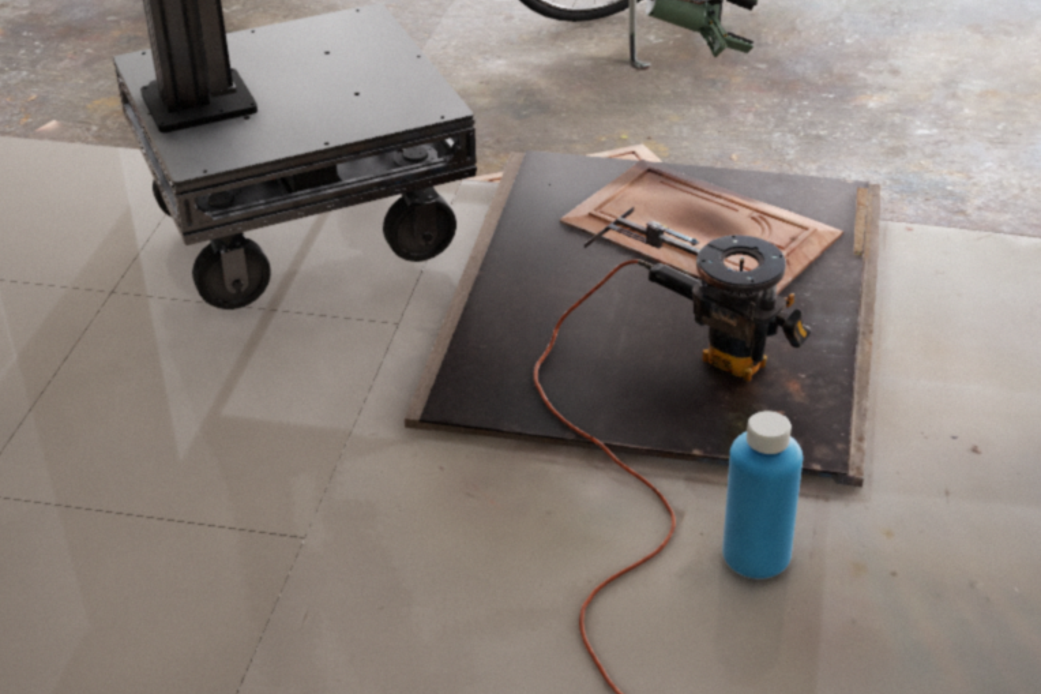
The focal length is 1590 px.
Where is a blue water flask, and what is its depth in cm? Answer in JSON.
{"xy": [754, 496], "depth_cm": 245.1}
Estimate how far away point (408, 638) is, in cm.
247.3
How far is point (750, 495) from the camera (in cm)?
245.4
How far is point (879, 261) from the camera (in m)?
3.281
